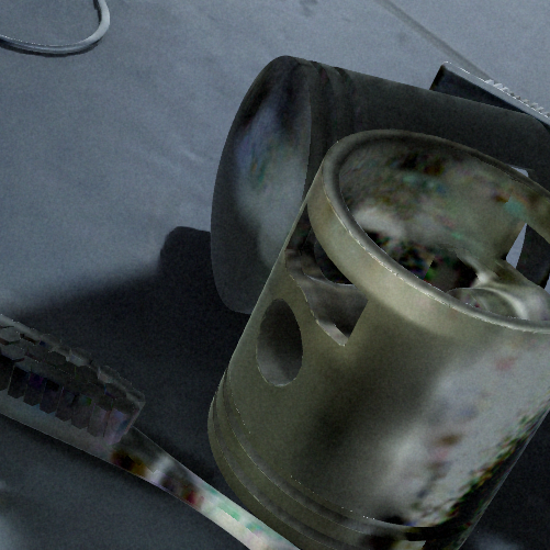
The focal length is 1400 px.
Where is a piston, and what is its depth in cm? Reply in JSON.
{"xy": [330, 430], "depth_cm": 24.0}
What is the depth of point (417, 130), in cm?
29.3
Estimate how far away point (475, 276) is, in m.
0.273
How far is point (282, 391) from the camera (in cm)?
24.5
